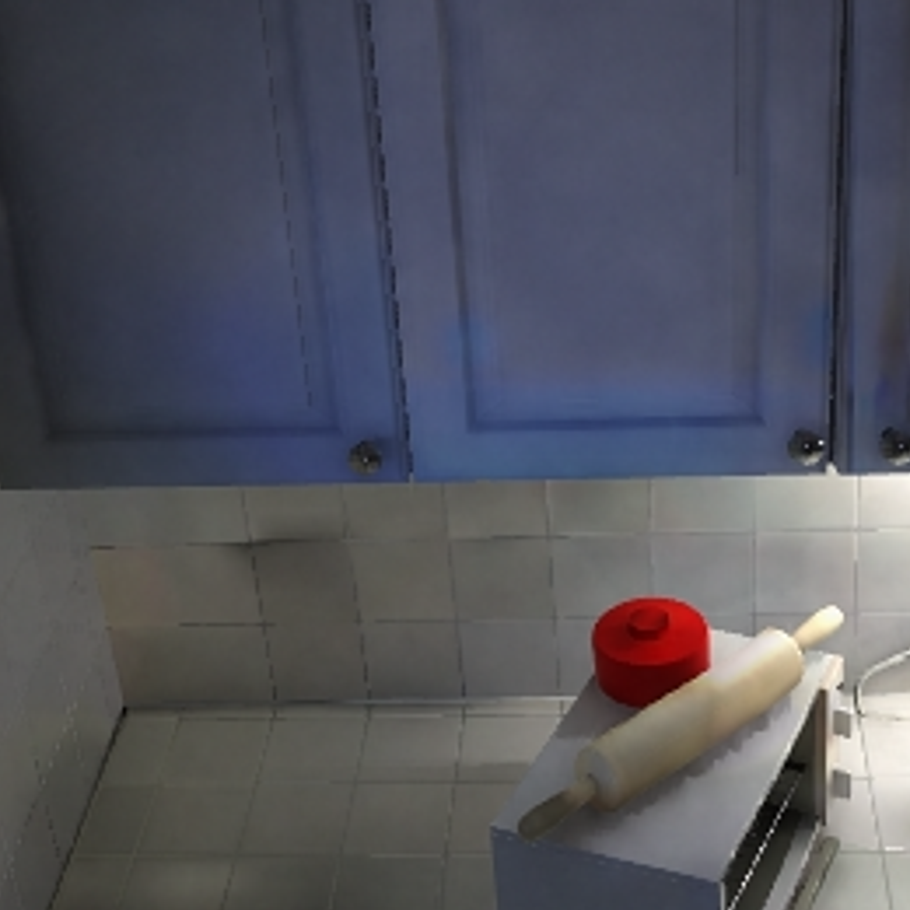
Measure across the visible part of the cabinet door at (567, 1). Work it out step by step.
Real span ~ 36.8 cm
Opposite edges: (368, 1), (843, 1)
Apparent span = 843 - 368 = 475 px
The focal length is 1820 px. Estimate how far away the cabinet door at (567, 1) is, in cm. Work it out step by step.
Distance from the camera = focal length * real span / apparent span = 1820 * 36.8 / 475 = 141.0 cm
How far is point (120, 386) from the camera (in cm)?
162.1
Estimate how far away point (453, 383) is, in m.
1.587
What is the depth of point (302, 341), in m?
1.584
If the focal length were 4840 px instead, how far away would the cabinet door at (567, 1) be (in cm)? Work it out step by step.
Distance from the camera = focal length * real span / apparent span = 4840 * 36.8 / 475 = 375.0 cm
